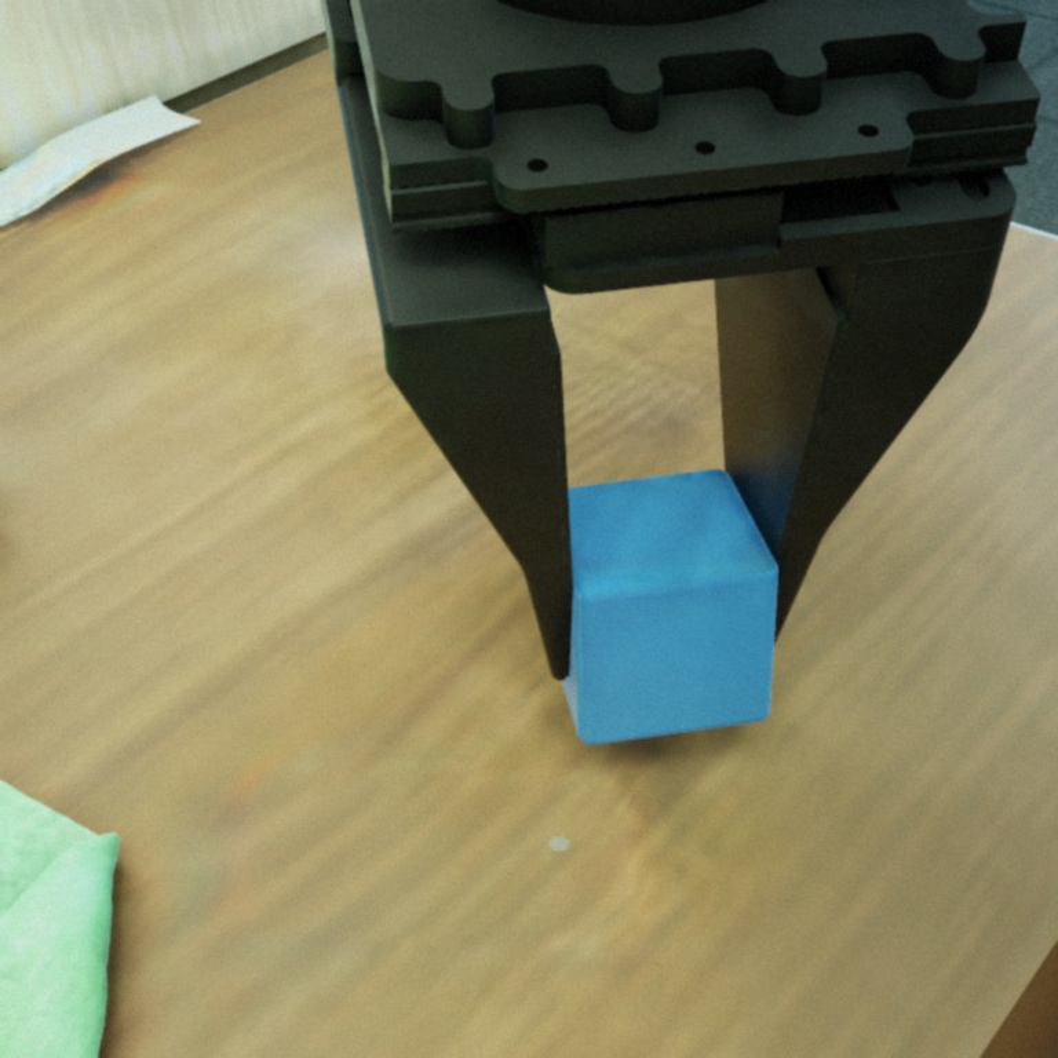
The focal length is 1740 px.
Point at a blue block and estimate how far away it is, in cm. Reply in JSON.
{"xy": [652, 660], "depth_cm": 26.2}
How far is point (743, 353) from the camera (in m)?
0.265
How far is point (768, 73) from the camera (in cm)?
21.0
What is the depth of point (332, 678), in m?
0.305
